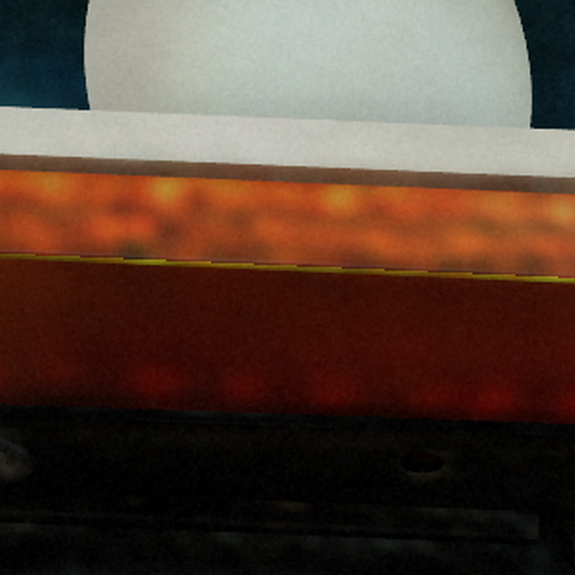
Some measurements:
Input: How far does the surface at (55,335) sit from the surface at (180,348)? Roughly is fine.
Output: 1 cm
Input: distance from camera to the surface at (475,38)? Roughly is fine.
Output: 12 cm
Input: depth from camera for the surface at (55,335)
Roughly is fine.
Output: 11 cm
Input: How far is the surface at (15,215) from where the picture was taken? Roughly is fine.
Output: 10 cm
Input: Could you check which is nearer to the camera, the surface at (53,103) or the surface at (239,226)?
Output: the surface at (239,226)
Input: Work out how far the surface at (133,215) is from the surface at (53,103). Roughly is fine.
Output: 6 cm
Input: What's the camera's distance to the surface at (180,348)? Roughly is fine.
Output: 11 cm
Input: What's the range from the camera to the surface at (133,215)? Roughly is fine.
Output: 10 cm
